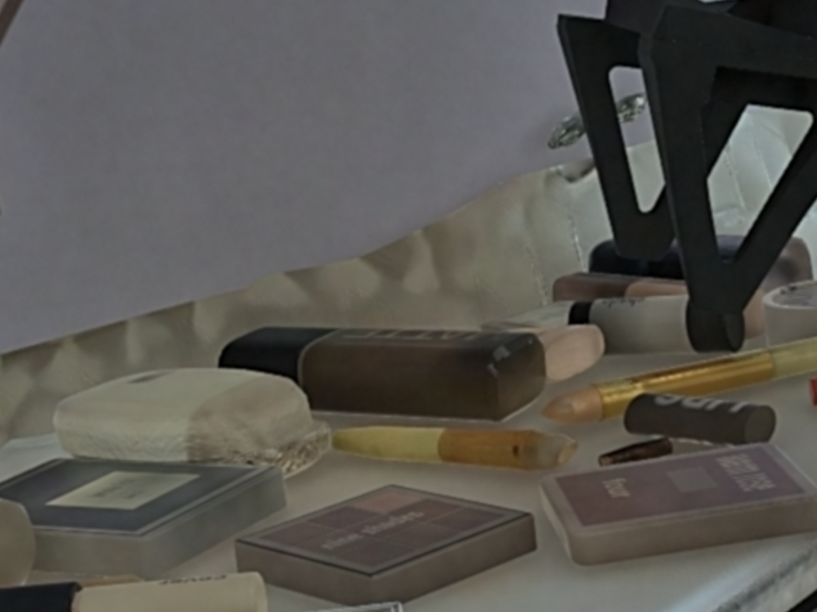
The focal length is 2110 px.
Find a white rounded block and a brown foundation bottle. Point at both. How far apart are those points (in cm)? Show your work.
White rounded block: at (252, 401), depth ≈ 68.0 cm
Brown foundation bottle: at (438, 382), depth ≈ 71.9 cm
Gap across the image ≈ 6.0 cm
Depth gap = 71.9 - 68.0 = 3.9 cm
Total distance = √(gap across the image² + depth gap²) = √(6.0² + 3.9²) = 7.2 cm
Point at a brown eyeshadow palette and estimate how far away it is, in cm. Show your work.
Pixel: (378, 543)
Edges: (276, 587), (501, 506)
Span in the image = √((501 - 276)² + (587 - 506)²) = 239 px
True span ≈ 6.6 cm
Distance from the camera = focal length · true span / span in the image = 2110 · 6.6 / 239 = 58.3 cm
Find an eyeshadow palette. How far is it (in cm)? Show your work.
Pixel: (708, 503)
Edges: (551, 523), (813, 482)
Span in the image = √((813 - 551)² + (523 - 482)²) = 265 px
True span ≈ 7.2 cm
Distance from the camera = focal length · true span / span in the image = 2110 · 7.2 / 265 = 57.3 cm
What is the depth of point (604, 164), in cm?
65.8
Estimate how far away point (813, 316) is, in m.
0.744
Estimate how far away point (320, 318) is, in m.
0.833
